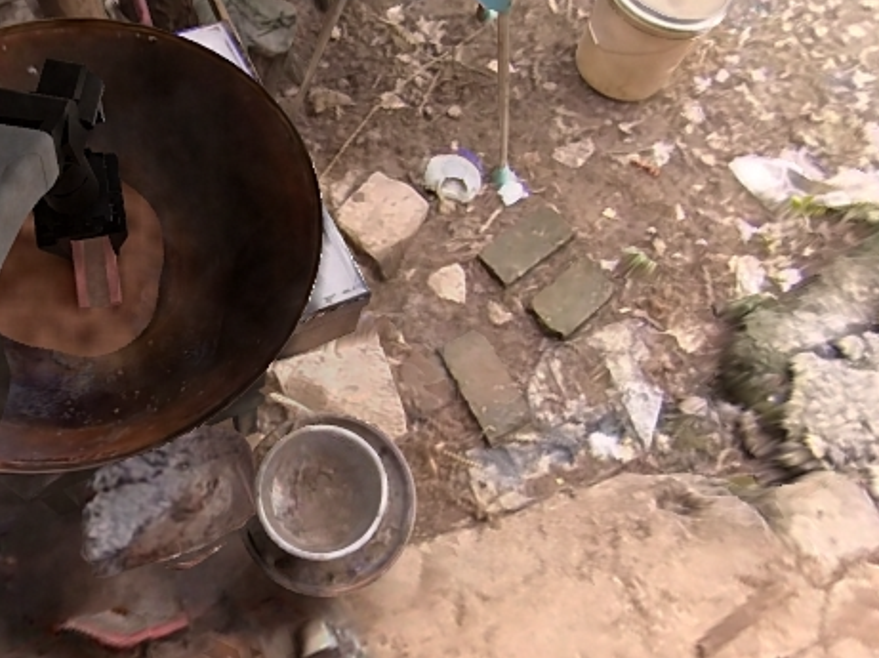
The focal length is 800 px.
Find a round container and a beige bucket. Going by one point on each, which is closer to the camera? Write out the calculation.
Round container: pixel (321, 470), depth ≈ 125.7 cm
Beige bucket: pixel (622, 33), depth ≈ 197.3 cm
Depths: 125.7 < 197.3
Closer to the camera: round container
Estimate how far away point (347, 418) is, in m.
1.297
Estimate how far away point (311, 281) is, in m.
0.838
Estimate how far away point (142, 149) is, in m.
0.987
